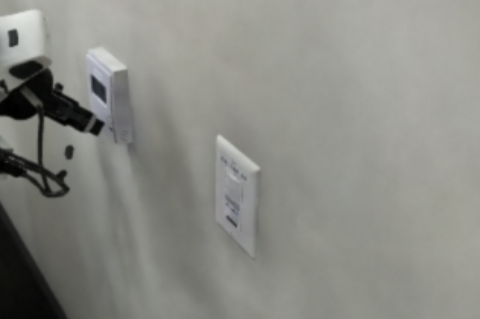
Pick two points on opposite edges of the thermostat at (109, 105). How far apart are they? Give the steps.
Physical size ≈ 12.7 cm
Endpoints: (105, 50), (113, 142)
Size in pixels = sqrt((113 - 105)^2 + (142 - 50)^2) = 92 px
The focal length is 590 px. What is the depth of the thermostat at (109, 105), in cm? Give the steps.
Depth = focal length * physical size / size in pixels = 590 * 12.7 / 92 = 81.4 cm
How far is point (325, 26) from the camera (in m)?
0.434
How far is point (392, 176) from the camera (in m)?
0.425
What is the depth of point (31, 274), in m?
1.945
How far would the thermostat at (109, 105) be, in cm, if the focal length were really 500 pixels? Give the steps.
Depth = focal length * physical size / size in pixels = 500 * 12.7 / 92 = 69.0 cm
